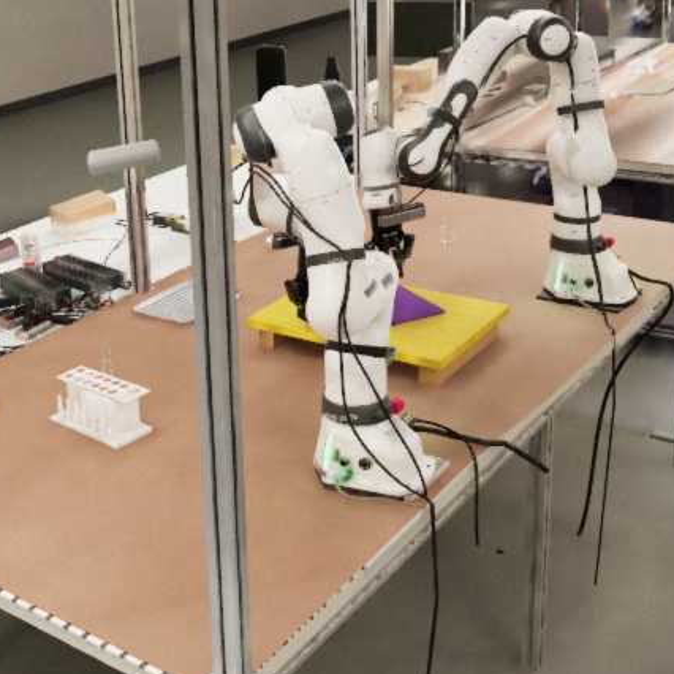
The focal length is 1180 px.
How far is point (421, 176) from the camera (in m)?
2.70
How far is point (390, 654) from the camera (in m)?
2.81
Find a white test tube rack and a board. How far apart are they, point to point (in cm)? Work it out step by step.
White test tube rack: pixel (121, 429), depth ≈ 238.8 cm
Board: pixel (424, 340), depth ≈ 256.1 cm
Offset in the image plane ≈ 67.1 cm
Depth offset = 256.1 − 238.8 = 17.3 cm
Straight-line distance = √(offset in the image plane² + depth offset²) = √(67.1² + 17.3²) = 69.3 cm
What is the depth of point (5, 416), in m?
2.51
